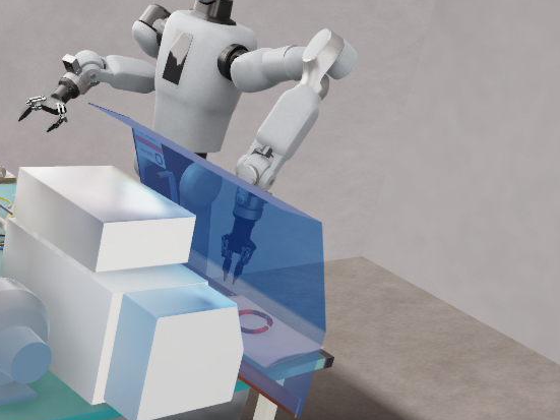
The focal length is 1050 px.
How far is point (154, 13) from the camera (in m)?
3.119
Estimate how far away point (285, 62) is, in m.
2.759
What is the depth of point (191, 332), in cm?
210.1
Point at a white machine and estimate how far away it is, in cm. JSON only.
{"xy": [128, 253], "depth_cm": 214.4}
